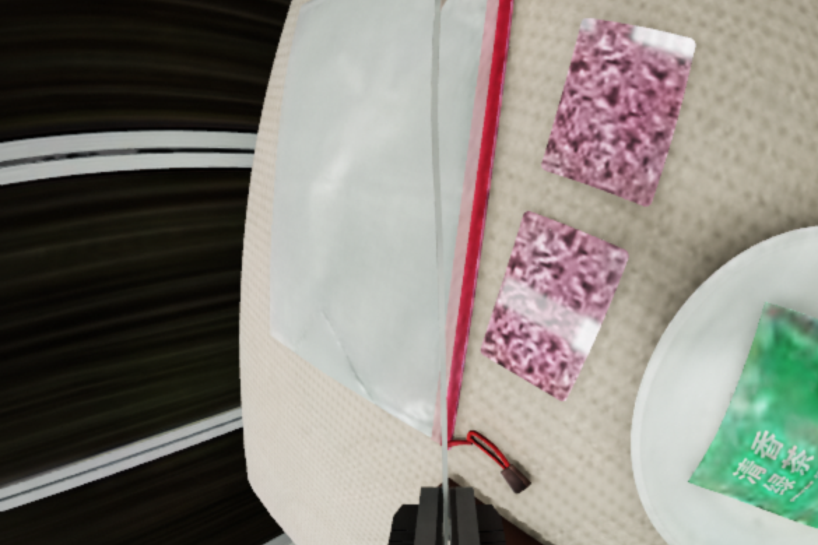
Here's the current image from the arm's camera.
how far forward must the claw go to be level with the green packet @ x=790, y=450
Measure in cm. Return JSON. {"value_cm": 1.0}
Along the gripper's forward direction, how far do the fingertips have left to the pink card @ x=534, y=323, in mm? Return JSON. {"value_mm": 111}
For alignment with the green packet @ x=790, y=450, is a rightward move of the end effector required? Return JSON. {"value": true}
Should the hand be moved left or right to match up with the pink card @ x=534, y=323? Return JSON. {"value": "right"}
